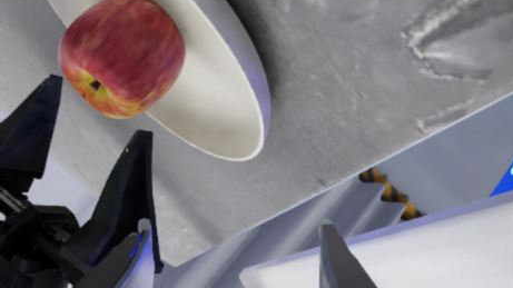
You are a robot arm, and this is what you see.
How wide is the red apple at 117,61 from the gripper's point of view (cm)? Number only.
7.4
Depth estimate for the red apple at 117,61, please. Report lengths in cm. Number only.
36.2
